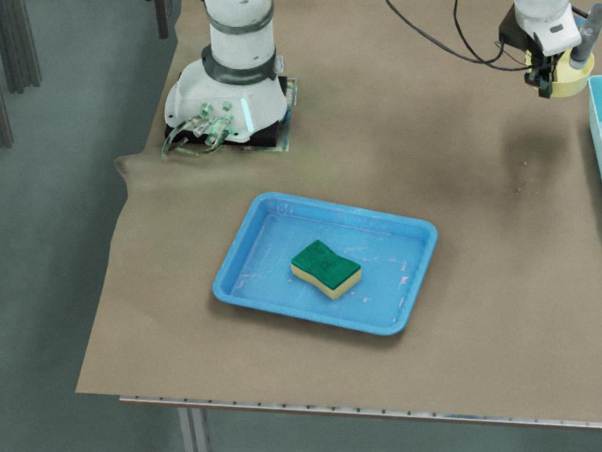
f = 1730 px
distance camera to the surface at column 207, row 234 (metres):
2.99
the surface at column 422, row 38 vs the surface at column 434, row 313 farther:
surface at column 422, row 38
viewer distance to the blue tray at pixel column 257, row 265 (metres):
2.93
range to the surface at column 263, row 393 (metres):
2.74
